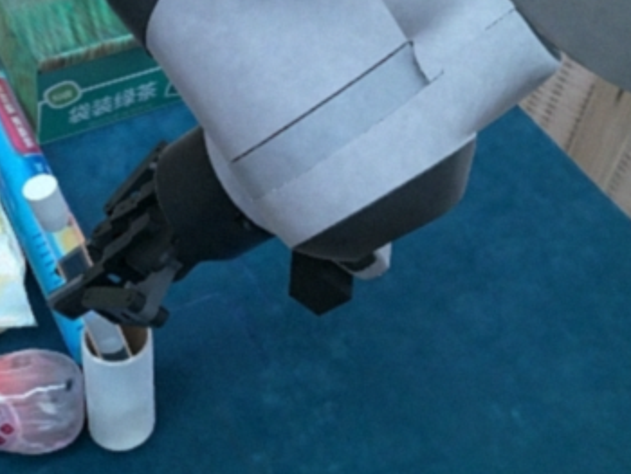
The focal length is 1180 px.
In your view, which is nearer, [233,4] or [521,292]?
[233,4]

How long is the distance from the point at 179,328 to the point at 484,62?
17.64 inches

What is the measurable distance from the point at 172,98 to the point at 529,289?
1.162 feet

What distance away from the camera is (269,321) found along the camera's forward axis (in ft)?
3.010

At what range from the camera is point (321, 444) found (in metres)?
0.853

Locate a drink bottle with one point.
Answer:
[47,413]

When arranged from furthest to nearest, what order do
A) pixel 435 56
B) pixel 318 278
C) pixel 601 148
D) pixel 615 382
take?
pixel 601 148, pixel 615 382, pixel 318 278, pixel 435 56

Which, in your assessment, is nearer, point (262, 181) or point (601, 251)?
point (262, 181)

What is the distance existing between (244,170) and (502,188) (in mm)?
596

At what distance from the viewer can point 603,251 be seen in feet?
3.372

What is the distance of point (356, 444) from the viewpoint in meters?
0.858

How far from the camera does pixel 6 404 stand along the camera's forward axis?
30.05 inches

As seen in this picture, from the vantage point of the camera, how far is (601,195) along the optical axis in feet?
3.524

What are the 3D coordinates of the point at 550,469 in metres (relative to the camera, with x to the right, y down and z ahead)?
(0.170, 0.169, 0.872)

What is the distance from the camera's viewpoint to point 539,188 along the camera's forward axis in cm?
106.7

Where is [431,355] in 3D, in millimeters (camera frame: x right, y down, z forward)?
(90, 92, 922)

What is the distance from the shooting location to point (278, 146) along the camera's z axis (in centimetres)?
47.8

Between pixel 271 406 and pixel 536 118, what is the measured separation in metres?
0.781

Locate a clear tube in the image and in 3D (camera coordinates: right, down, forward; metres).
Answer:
(60,242), at (-0.149, 0.003, 0.688)
